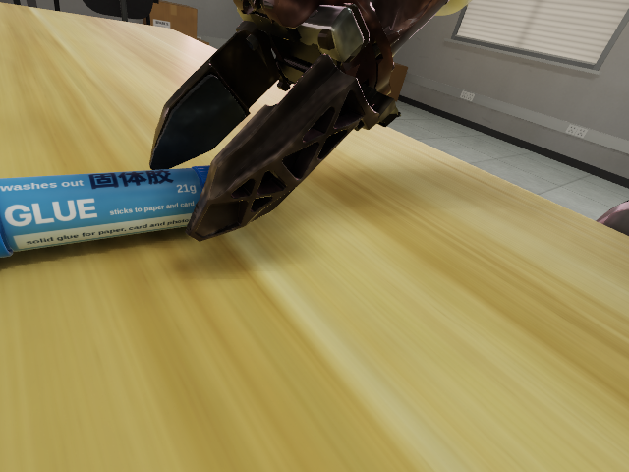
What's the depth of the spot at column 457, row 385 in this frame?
4.2 in
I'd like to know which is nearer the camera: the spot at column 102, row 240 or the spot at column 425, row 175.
The spot at column 102, row 240
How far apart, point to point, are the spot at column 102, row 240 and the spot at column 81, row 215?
0.8 in
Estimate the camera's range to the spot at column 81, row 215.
4.4 in
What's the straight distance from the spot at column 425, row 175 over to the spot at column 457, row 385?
7.7 in
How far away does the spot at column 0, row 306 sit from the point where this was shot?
3.8 in
